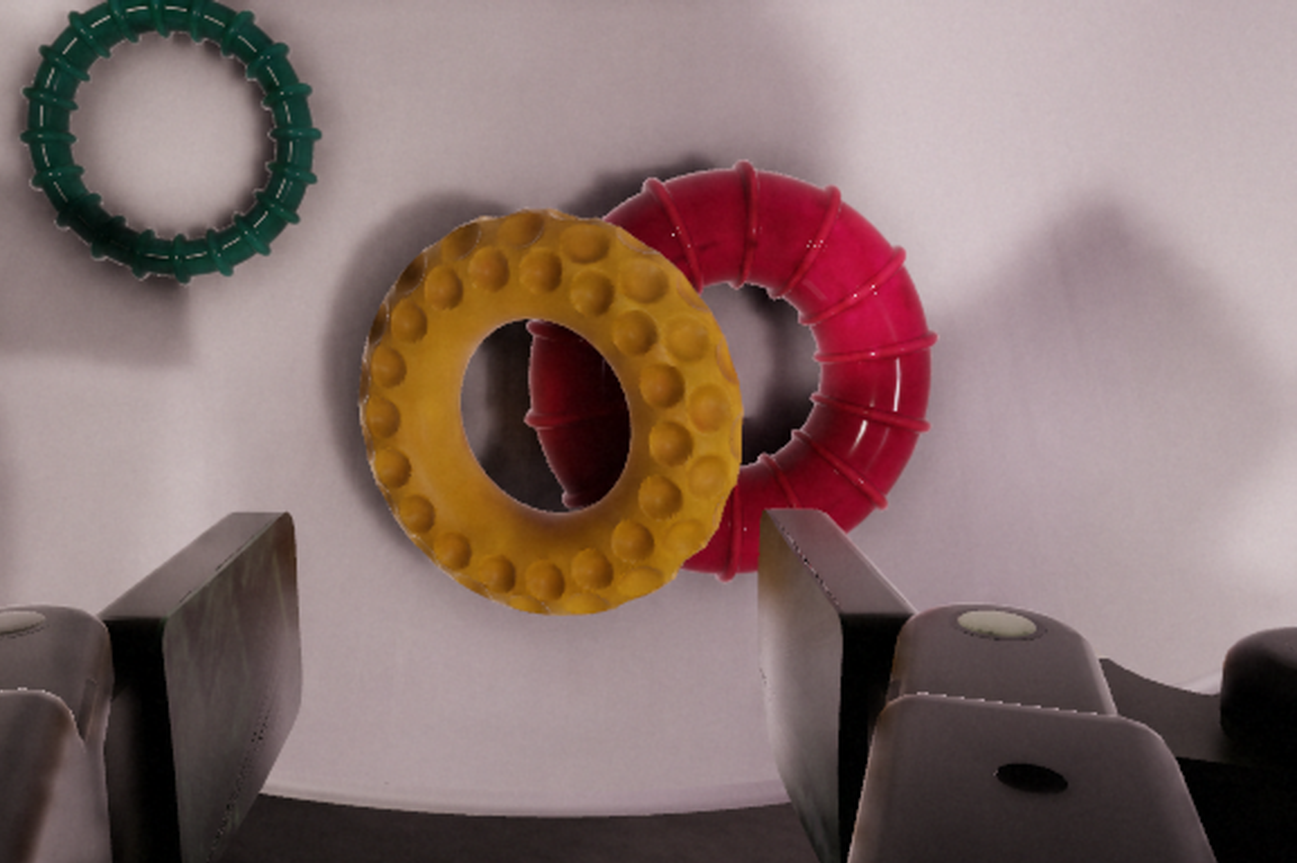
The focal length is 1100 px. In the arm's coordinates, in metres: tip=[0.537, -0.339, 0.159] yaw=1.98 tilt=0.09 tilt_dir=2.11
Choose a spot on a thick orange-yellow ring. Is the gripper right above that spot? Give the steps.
Thick orange-yellow ring: at (545, 551)
Going straight down, the gripper lands at: (502, 418)
Gap right in the image ≈ 0.008 m
Gap up in the image ≈ -0.024 m
Image right, in the arm's axes = (cos(yaw), sin(yaw)) = (cos(1.98), sin(1.98)) = (-0.398, 0.917)
Image up, in the arm's axes = (-sin(yaw), cos(yaw)) = (-0.917, -0.398)
Move = gap right * image right + gap up * image up = 0.008 * (-0.398, 0.917) + (-0.024) * (-0.917, -0.398) = (0.019, 0.017) m
New position = tip + move = (0.537, -0.339) + (0.019, 0.017) = (0.556, -0.322) m
Length of the move = sqrt(0.019^2 + 0.017^2) = 0.025 m
Lined up (within 0.02 m)? 0.025 >= 0.02, so no
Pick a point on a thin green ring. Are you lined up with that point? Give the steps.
Thin green ring: at (120, 246)
Going straight down, the gripper lands at: (502, 418)
Gap right in the image ≈ -0.083 m
Gap up in the image ≈ 0.040 m
Image right, in the arm's axes = (cos(yaw), sin(yaw)) = (cos(1.98), sin(1.98)) = (-0.398, 0.917)
Image up, in the arm's axes = (-sin(yaw), cos(yaw)) = (-0.917, -0.398)
Move = gap right * image right + gap up * image up = -0.083 * (-0.398, 0.917) + 0.040 * (-0.917, -0.398) = (-0.004, -0.092) m
New position = tip + move = (0.537, -0.339) + (-0.004, -0.092) = (0.533, -0.431) m
Length of the move = sqrt((-0.004)^2 + (-0.092)^2) = 0.092 m
Lined up (within 0.02 m)? 0.092 >= 0.02, so no
